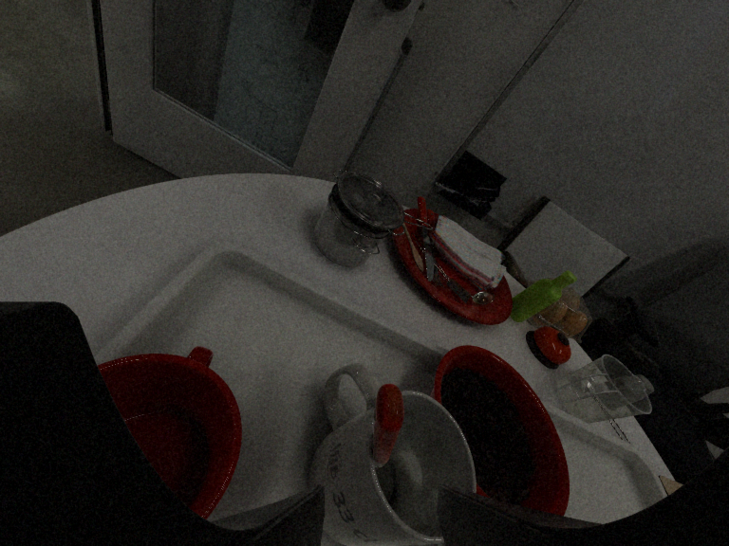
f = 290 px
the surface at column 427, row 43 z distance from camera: 97 cm
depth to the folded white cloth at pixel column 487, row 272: 53 cm
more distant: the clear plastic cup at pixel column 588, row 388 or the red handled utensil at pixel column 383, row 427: the clear plastic cup
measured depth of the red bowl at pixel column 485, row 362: 35 cm
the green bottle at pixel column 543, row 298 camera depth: 49 cm
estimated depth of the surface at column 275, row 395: 26 cm
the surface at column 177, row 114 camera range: 115 cm
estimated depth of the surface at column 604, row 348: 135 cm
